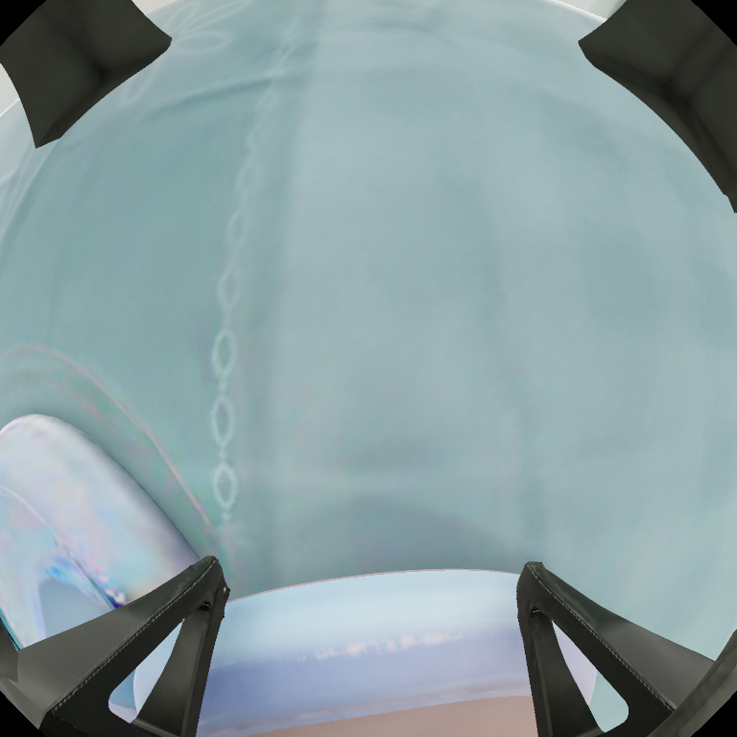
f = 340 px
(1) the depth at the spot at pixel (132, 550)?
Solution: about 4.0 in
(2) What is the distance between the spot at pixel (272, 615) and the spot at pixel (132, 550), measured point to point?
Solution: about 2.7 in
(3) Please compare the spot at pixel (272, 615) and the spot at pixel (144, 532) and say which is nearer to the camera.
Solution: the spot at pixel (272, 615)
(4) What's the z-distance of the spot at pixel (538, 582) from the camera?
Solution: about 2.8 in
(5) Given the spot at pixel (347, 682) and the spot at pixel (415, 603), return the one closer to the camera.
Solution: the spot at pixel (347, 682)
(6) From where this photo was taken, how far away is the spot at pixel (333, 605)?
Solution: about 3.4 in
